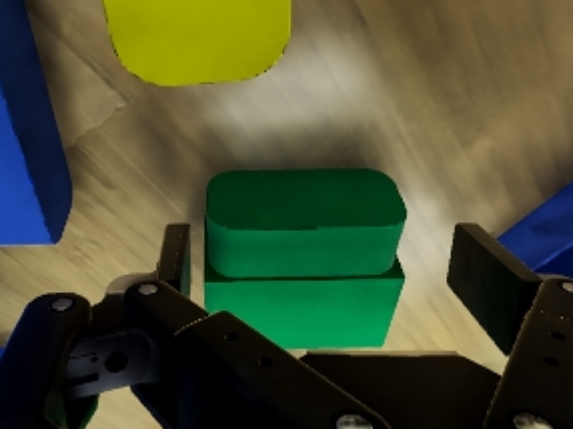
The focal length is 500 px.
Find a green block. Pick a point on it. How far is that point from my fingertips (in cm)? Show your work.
Where the fingertips would meet: at (315, 238), depth: about 17.2 cm
Green block: at (339, 229), depth: about 14.3 cm
Forward = object depth - fingertip depth = 14.3 - 17.2 = -2.9 cm
Right of the fingertips: about 0.2 cm
Down from the fingertips: about -0.6 cm
Distance = sqrt(forward^2 + right^2 + down^2) = sqrt((-2.9)^2 + 0.2^2 + (-0.6)^2) = 3.0 cm
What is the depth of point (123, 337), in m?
0.110
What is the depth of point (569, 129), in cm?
15.9
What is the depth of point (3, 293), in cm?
20.7
